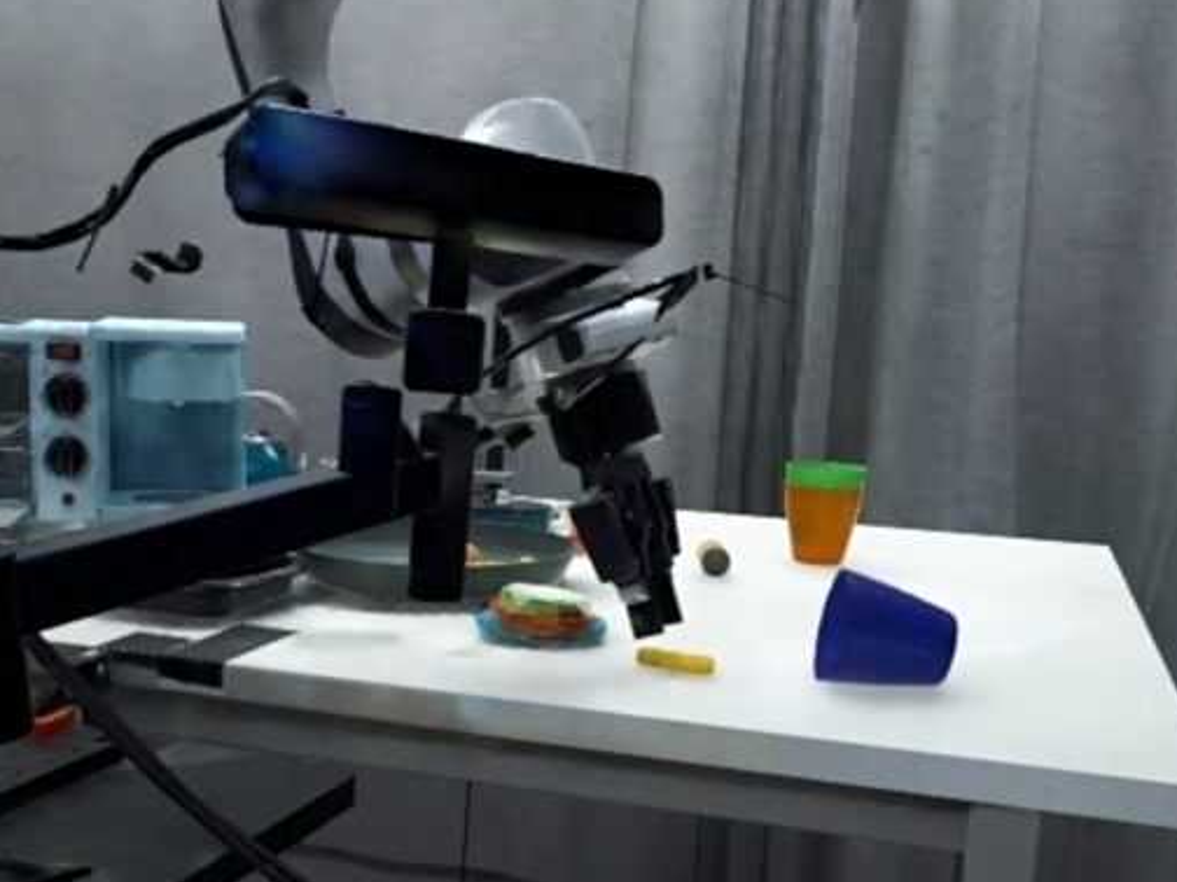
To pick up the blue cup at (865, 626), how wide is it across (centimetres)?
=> 6.6
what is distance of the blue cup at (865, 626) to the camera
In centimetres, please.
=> 92.5
